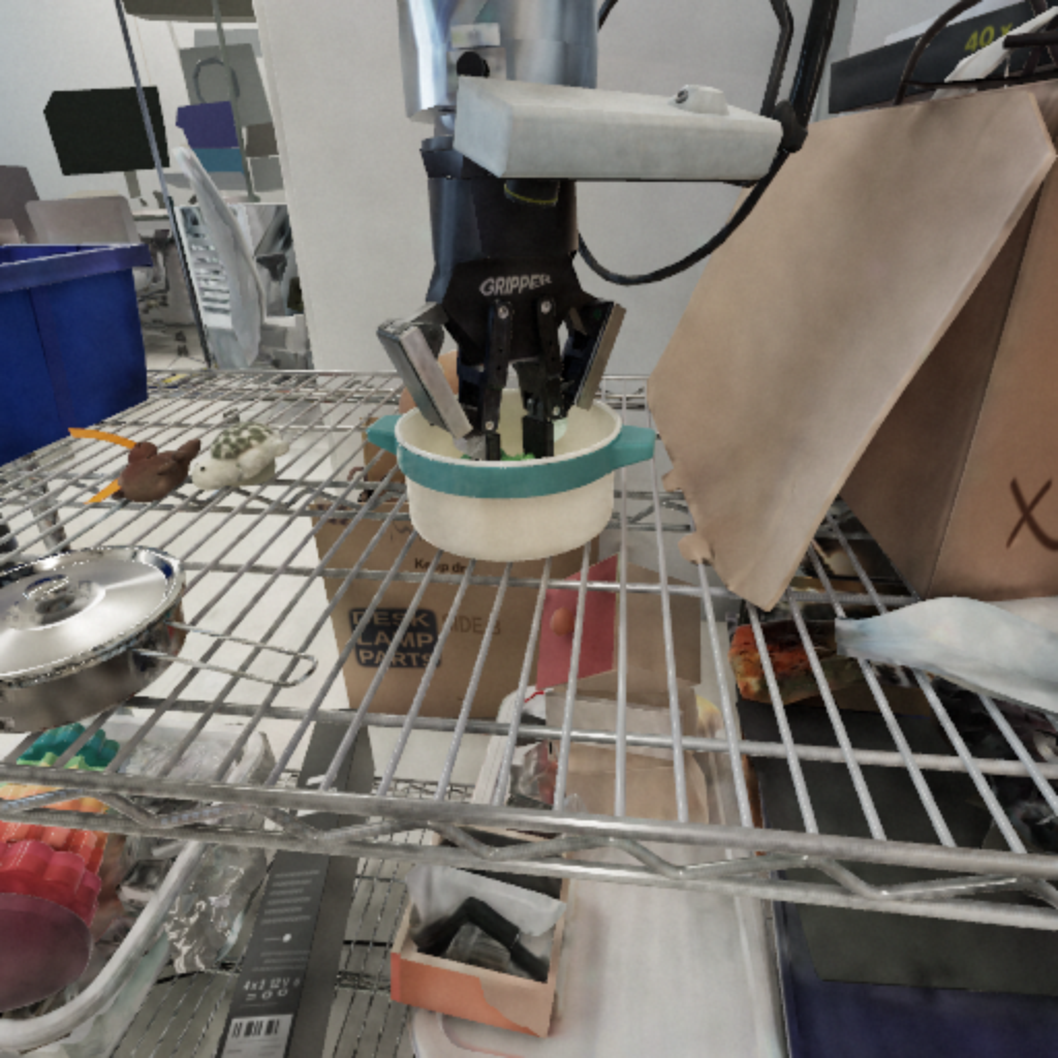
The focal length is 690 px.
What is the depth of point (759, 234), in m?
0.492
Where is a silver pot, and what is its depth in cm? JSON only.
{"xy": [83, 685], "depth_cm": 25.5}
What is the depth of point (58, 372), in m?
0.531
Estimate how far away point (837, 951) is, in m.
0.553
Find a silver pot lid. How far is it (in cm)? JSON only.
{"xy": [104, 598], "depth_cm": 28.4}
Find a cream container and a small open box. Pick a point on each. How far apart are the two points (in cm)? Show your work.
Cream container: pixel (457, 505), depth ≈ 34.7 cm
Small open box: pixel (474, 992), depth ≈ 52.4 cm
Gap across the image ≈ 36.7 cm
Depth gap = 52.4 - 34.7 = 17.7 cm
Straight-line distance = √(gap across the image² + depth gap²) = √(36.7² + 17.7²) = 40.7 cm
